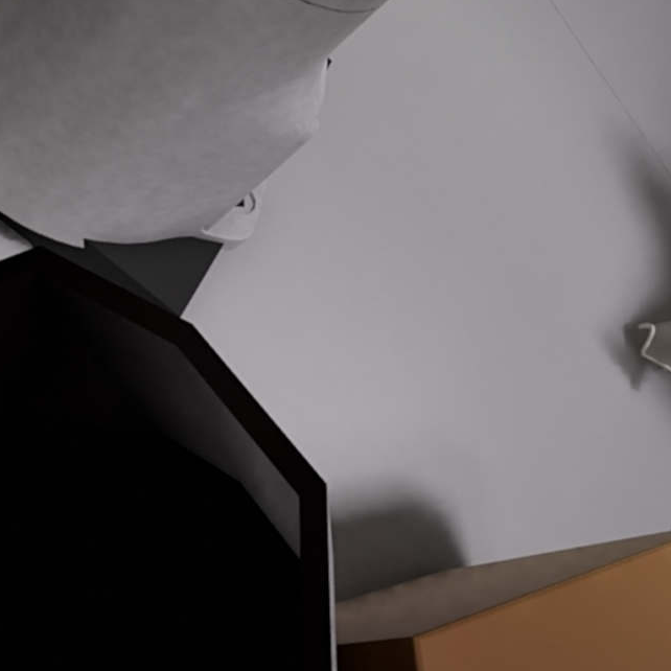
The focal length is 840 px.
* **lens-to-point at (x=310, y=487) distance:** 16.4 centimeters
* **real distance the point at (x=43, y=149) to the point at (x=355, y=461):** 21.2 centimeters
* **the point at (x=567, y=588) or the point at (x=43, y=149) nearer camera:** The point at (x=567, y=588)
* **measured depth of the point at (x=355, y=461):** 41.8 centimeters
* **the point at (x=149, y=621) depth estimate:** 23.9 centimeters
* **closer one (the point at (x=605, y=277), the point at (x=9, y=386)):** The point at (x=9, y=386)
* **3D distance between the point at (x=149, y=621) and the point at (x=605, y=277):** 50.8 centimeters
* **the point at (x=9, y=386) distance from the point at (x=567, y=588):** 17.3 centimeters
